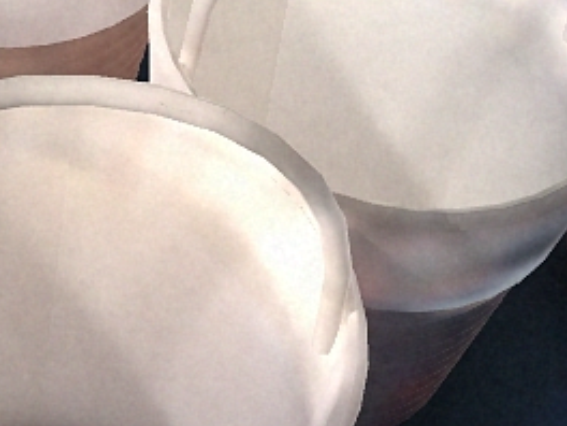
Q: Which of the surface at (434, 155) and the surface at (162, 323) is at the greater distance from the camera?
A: the surface at (434, 155)
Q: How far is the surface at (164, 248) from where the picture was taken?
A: 9.1 inches
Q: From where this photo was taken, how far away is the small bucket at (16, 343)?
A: 9.8 inches
